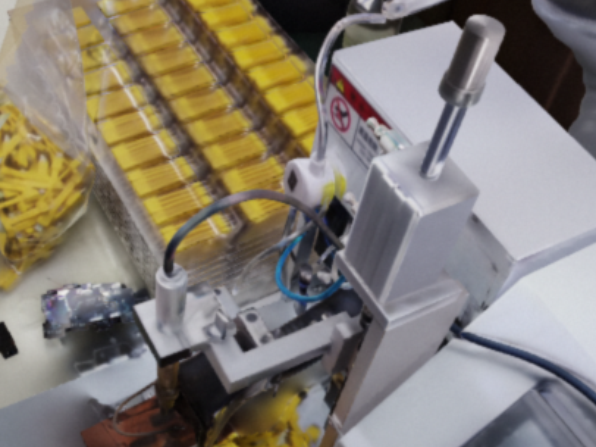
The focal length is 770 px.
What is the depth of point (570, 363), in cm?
41.7
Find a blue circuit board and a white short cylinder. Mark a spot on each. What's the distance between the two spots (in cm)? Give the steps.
Blue circuit board: pixel (80, 299), depth ≈ 71.1 cm
White short cylinder: pixel (319, 181), depth ≈ 56.3 cm
Offset in the image plane ≈ 22.7 cm
Depth offset = 71.1 − 56.3 = 14.8 cm
Straight-line distance = √(offset in the image plane² + depth offset²) = √(22.7² + 14.8²) = 27.1 cm
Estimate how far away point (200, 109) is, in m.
0.77
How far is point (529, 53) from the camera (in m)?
1.00
